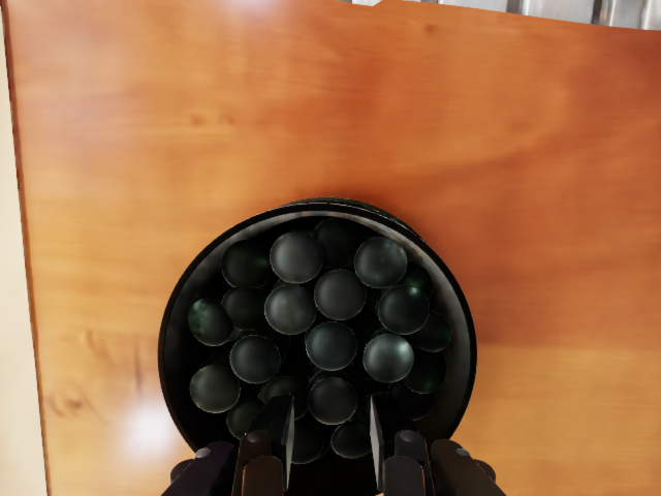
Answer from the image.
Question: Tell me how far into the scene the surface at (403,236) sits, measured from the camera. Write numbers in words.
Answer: one hundred eighty-three millimetres

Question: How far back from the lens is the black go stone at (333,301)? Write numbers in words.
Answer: one hundred ninety-two millimetres

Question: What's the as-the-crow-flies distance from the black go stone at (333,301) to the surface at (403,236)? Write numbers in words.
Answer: thirty-eight millimetres

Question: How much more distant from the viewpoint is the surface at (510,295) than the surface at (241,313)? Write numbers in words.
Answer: fifty-one millimetres

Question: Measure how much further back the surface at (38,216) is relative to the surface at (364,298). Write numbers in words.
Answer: forty-six millimetres

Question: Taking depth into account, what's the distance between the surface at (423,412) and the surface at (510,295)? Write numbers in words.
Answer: eighty-one millimetres

